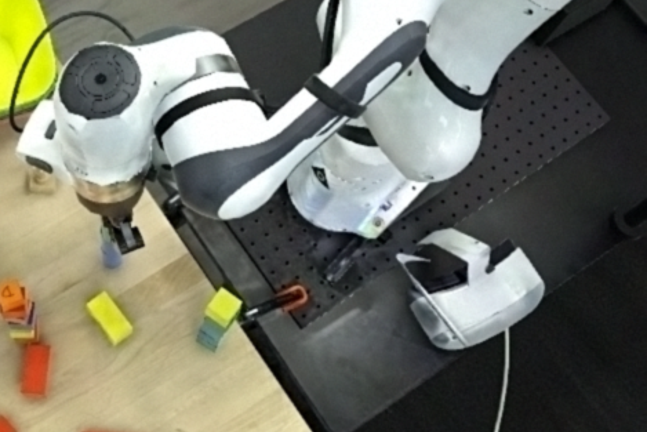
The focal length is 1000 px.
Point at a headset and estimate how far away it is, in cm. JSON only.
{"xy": [466, 320], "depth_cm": 135.6}
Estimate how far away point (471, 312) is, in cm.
136.0
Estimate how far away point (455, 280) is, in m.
1.379
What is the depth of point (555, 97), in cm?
158.6
